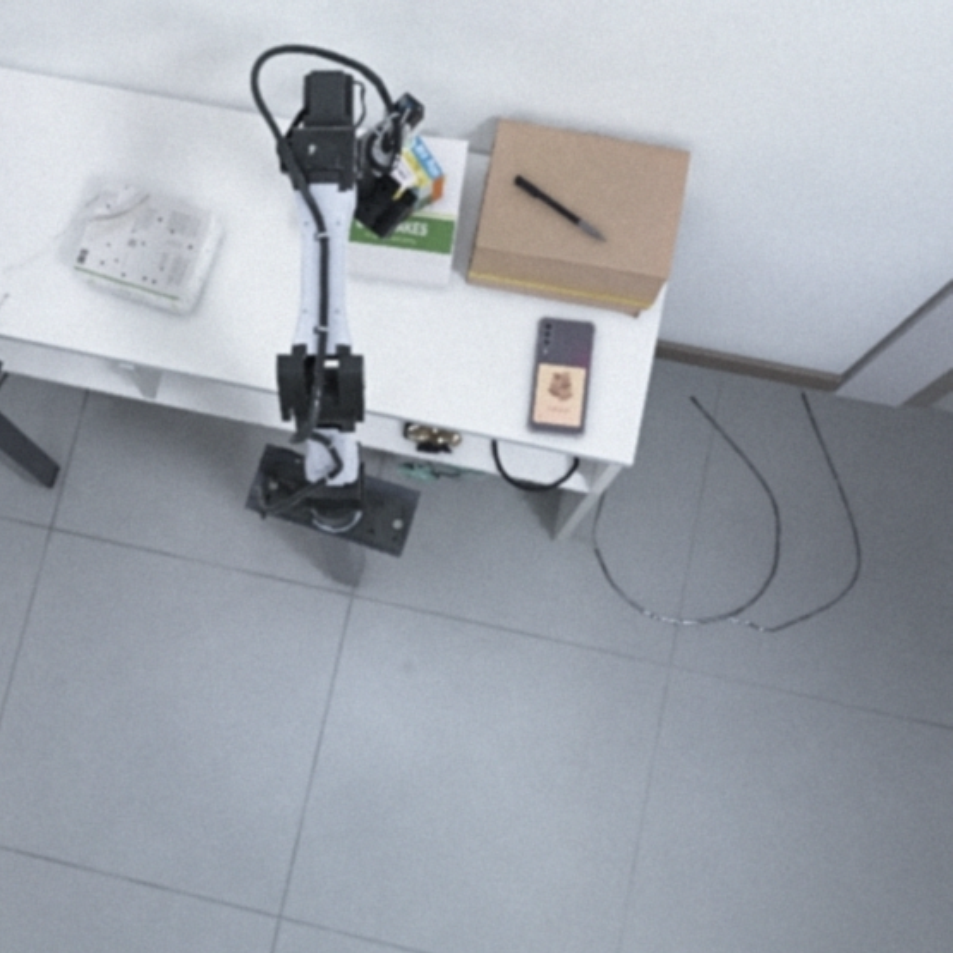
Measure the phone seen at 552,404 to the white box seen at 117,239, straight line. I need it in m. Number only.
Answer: 0.64
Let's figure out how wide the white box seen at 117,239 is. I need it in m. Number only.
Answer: 0.18
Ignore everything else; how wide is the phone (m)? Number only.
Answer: 0.08
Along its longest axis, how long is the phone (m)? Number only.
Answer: 0.17
